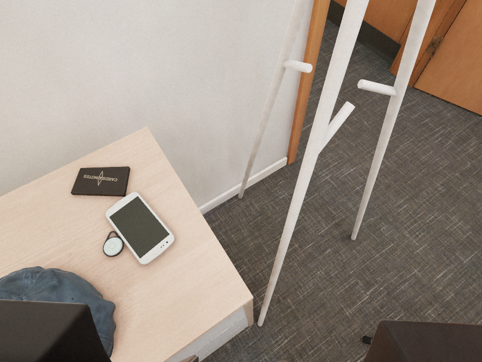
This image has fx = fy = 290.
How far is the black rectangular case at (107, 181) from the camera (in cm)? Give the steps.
Real size ≈ 10.0 cm
Endpoints: (74, 181), (128, 181)
Size in the image = 128 - 74 = 54 px
Depth = focal length · real size / size in the image = 290 · 10.0 / 54 = 53.7 cm
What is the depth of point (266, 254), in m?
1.14
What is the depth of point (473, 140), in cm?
138.1
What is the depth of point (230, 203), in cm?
125.3
